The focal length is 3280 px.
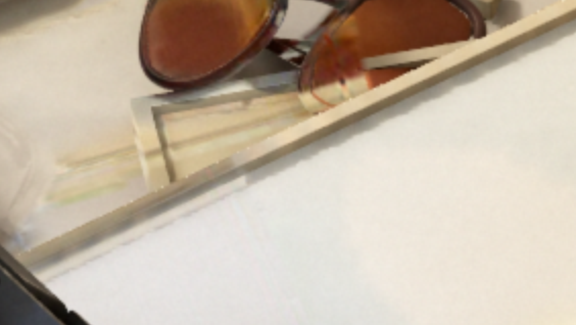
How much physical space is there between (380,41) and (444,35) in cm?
2.4

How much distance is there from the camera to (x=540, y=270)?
107.8cm

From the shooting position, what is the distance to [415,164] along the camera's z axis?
111.5 cm

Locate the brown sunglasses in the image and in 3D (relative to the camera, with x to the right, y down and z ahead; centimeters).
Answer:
(186, 5), at (-3.8, -5.9, 123.2)

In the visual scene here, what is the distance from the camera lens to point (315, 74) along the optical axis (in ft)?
3.92

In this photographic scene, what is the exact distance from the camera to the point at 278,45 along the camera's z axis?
1254 millimetres

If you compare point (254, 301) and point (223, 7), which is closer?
point (254, 301)

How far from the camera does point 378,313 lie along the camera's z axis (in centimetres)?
106.9

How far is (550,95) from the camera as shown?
1135 millimetres

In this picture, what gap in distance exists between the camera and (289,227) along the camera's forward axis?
3.600 feet

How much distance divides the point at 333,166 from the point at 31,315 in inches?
10.83

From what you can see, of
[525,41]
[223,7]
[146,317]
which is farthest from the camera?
[223,7]

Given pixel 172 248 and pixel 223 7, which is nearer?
pixel 172 248

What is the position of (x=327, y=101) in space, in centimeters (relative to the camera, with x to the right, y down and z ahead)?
(1.4, -2.2, 118.6)

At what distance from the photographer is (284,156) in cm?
112.1

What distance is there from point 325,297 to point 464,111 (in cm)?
9.7

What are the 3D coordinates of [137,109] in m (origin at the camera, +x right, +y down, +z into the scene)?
(-0.054, -0.019, 1.188)

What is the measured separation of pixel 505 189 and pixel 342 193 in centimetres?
5.5
